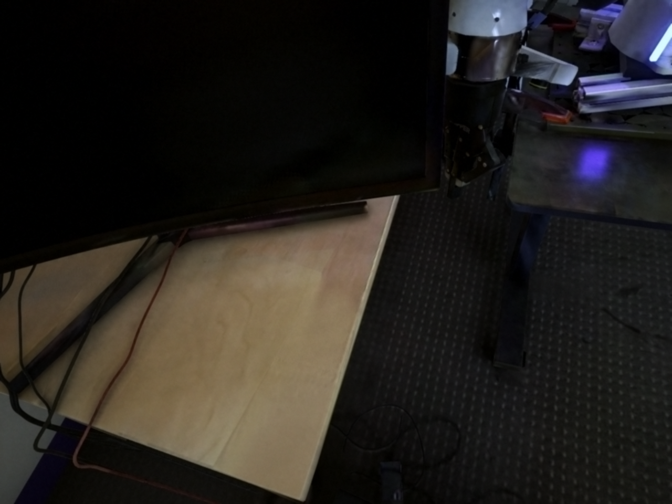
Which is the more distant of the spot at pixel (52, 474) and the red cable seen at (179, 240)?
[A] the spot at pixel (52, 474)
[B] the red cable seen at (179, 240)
A
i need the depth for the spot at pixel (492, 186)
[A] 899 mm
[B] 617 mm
A
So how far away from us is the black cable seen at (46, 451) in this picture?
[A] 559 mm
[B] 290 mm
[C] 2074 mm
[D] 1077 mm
A
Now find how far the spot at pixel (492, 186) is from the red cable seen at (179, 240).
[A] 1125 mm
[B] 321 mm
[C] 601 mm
C
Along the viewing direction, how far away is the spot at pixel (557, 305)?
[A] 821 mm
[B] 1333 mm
B
